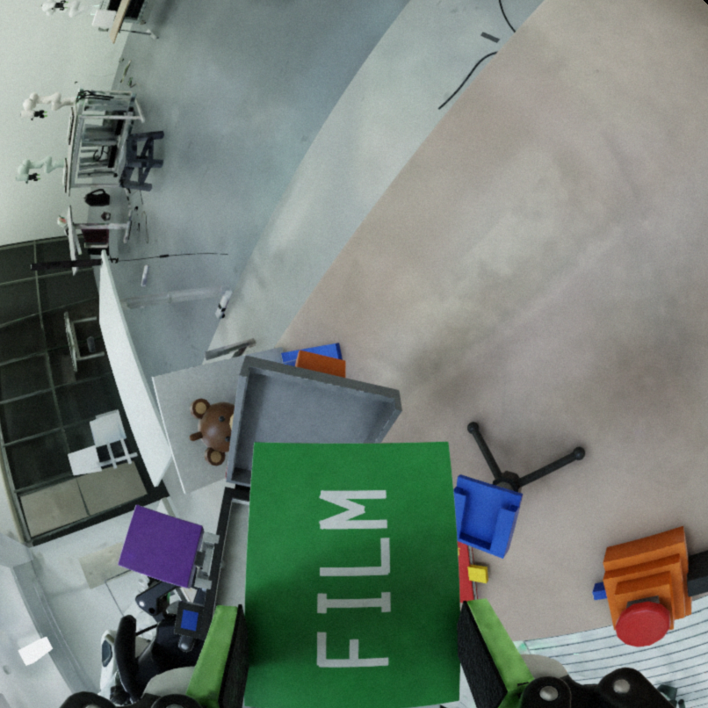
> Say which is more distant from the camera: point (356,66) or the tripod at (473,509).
Point (356,66).
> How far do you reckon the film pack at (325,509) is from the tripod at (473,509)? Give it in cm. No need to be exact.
22 cm.
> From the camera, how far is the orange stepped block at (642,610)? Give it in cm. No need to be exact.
20 cm.
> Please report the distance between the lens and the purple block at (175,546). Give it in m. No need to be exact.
0.20 m.
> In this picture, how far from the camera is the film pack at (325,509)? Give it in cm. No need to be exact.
11 cm.
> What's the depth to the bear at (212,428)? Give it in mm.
422 mm.
